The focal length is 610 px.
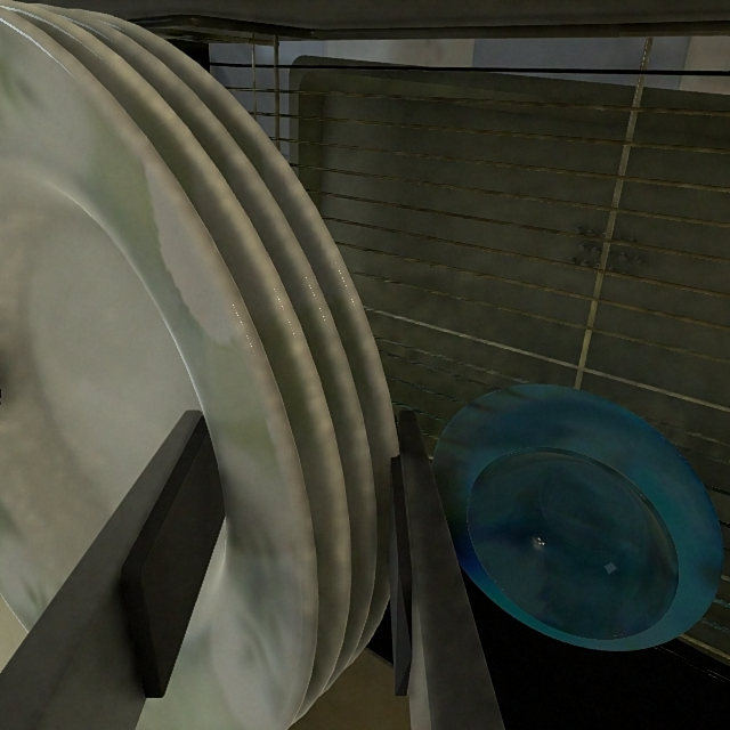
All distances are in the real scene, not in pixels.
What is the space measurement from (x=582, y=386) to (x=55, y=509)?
0.413m

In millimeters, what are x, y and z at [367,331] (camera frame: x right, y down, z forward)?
(1, -6, 118)

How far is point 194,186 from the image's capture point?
0.108m

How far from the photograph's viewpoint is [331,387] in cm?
11.5

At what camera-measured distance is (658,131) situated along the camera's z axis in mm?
417

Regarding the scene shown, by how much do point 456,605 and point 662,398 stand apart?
1.451 feet

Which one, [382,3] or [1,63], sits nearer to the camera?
[1,63]

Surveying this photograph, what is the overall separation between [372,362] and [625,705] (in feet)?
2.474

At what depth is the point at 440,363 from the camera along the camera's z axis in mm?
588

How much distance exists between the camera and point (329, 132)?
584 mm

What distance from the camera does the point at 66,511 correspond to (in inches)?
8.48

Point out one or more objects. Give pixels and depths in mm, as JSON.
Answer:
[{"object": "blue bowl", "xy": [599, 577], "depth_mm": 448}]

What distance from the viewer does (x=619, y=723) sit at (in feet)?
2.320

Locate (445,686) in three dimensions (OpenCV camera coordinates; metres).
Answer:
(0.010, 0.039, 0.074)

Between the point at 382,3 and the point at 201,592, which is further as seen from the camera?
the point at 382,3

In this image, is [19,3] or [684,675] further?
[684,675]

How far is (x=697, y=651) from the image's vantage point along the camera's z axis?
24.46 inches

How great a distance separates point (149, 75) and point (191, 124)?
13 mm
